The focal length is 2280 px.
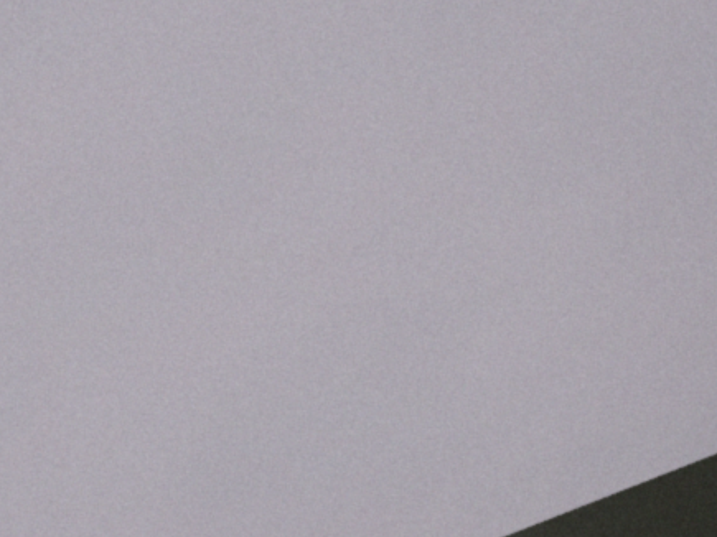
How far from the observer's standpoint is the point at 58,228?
116.5cm

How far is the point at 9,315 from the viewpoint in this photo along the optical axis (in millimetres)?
1181

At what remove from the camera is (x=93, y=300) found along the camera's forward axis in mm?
1212

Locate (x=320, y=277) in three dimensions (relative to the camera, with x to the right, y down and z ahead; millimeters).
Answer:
(-22, 5, 1314)

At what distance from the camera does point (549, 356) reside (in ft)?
4.932

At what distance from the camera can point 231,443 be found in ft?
4.456

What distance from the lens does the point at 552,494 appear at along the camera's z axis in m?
1.611

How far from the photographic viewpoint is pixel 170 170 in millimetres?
1189

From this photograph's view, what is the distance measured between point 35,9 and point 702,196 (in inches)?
22.55

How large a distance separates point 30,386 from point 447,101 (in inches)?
11.17

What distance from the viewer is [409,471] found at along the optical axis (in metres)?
1.488

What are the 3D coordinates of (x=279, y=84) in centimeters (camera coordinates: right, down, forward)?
(-4.2, -9.6, 119.9)

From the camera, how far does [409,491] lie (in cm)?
150.2

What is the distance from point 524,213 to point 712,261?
210 millimetres

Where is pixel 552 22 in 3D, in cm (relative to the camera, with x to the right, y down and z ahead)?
(10.9, -13.9, 130.1)
